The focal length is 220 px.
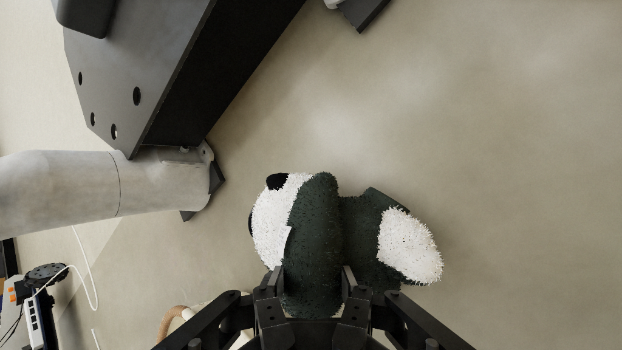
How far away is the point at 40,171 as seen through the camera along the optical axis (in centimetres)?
27.0

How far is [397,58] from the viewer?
25.0cm

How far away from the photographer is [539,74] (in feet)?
0.62

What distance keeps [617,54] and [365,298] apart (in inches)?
10.34

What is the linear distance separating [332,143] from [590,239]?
252 mm

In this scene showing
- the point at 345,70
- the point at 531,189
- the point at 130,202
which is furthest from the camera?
the point at 130,202

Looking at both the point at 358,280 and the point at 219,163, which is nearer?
the point at 358,280

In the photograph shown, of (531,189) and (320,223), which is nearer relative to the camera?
(320,223)

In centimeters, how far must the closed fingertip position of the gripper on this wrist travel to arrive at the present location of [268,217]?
6.8

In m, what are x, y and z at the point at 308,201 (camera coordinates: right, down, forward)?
(-0.002, 0.022, 0.180)

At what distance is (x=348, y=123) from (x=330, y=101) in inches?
1.66

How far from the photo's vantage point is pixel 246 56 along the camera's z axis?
316 mm

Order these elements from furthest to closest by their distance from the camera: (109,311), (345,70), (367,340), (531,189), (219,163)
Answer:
1. (109,311)
2. (219,163)
3. (345,70)
4. (531,189)
5. (367,340)

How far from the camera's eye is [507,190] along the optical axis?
206 mm

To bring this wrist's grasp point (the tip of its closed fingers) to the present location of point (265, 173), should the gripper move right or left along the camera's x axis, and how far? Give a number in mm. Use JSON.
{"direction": "left", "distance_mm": 77}

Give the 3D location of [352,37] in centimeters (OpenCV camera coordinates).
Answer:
(5.2, -17.3, 27.7)

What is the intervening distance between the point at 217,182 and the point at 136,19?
0.26 m

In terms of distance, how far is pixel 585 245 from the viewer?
0.596 feet

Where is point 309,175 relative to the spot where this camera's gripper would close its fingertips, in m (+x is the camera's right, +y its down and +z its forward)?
(-0.003, -0.084, 0.057)

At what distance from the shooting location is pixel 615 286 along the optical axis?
0.17 m

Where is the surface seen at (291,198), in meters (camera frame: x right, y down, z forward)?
(-0.018, 0.022, 0.202)

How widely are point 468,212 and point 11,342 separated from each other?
1.95 metres

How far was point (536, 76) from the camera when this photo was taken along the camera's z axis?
191 mm

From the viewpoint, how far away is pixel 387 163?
263mm

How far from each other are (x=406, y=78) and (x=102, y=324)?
140.7cm

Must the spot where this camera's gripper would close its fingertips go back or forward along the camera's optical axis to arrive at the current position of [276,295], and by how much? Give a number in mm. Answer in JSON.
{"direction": "back", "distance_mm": 32}

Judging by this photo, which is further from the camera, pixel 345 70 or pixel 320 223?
pixel 345 70
